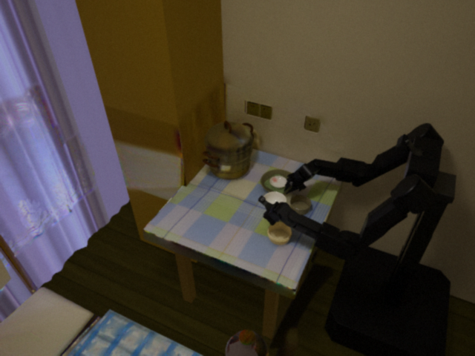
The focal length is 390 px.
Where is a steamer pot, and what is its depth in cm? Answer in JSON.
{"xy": [241, 169], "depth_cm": 221.1}
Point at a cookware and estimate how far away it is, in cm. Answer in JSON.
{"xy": [227, 142], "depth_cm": 208.8}
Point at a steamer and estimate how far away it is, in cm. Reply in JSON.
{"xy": [223, 158], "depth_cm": 212.0}
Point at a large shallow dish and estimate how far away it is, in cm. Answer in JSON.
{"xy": [277, 171], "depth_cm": 228.1}
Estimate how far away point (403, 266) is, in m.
1.972
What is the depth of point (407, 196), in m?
1.477
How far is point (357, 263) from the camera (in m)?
2.413
